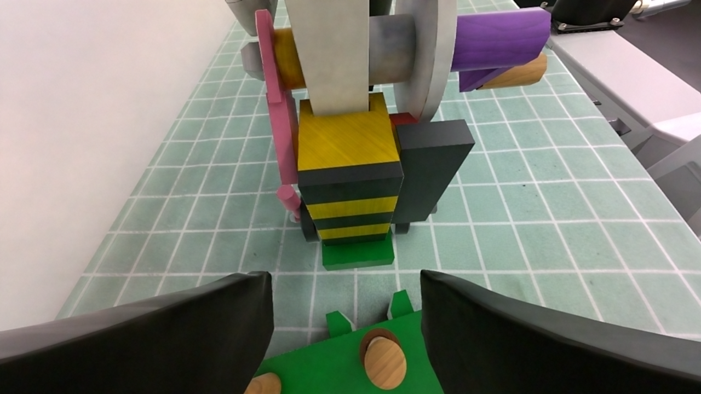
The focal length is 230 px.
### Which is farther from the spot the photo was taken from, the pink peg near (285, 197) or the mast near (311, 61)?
the pink peg

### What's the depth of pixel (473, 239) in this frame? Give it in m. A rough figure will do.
~0.22 m

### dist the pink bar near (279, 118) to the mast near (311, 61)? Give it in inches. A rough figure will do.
~1 in

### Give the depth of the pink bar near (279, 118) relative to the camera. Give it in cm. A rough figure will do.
~8 cm

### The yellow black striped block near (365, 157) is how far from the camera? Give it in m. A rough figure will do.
~0.07 m

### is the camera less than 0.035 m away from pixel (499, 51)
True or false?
false

